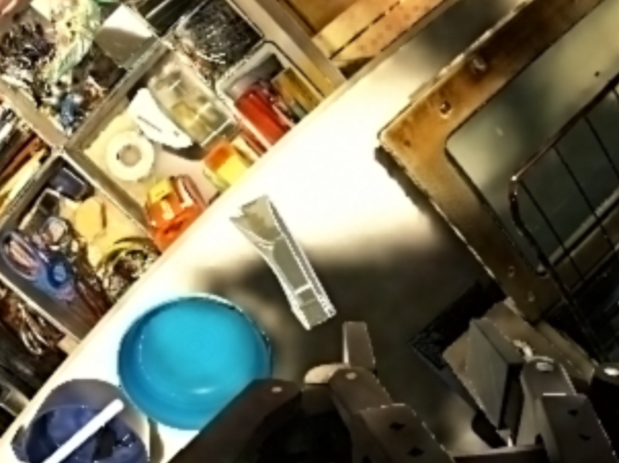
vertical distance from gripper axis to the oven wire rack at (531, 162) (gripper frame)? Use a full sentence.
On the wrist cam picture, the oven wire rack at (531, 162) is away from where the fingers aim, vertically, by 5.8 centimetres up.
How far ahead of the fingertips, along the gripper's axis, is the oven wire rack at (531, 162)? Use a full sentence.
Looking down the gripper's axis, the fingertips are behind the oven wire rack at (531, 162) by 9.7 centimetres.
am i left of the oven wire rack at (531, 162)
Reply YES or NO.
YES
what's the side-to-side gap from the fingers to the surface at (314, 222)
Use a full sentence.
The left/right displacement of the surface at (314, 222) relative to the tool tip is 3.3 centimetres left.
How much higher or lower than the tool line is the surface at (314, 222), as seen by the wrist camera? Use a full sentence.
To bring the jaws onto the surface at (314, 222) vertically in the wrist view, the gripper should travel 0.2 centimetres up.
Along the viewing direction, how far away is the surface at (314, 222)? Use a full sentence.
The surface at (314, 222) lies at roughly 37.6 centimetres from the camera.
